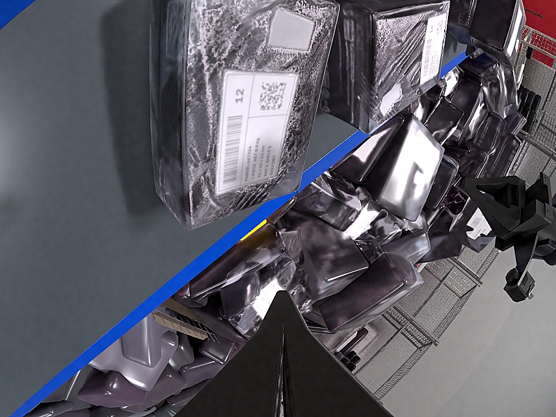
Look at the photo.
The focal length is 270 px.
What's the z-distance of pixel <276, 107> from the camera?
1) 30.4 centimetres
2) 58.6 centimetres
1) 30.4 centimetres
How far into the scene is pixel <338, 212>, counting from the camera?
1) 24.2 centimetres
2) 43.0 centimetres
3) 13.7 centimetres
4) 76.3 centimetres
4) 76.3 centimetres
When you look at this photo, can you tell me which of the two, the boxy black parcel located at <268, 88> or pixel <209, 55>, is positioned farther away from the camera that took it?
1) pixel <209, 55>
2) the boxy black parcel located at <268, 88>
2) the boxy black parcel located at <268, 88>
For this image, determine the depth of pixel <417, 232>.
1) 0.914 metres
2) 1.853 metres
1) 0.914 metres
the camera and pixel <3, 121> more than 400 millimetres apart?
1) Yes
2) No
2) No
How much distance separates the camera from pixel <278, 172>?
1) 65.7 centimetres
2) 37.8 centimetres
2) 37.8 centimetres
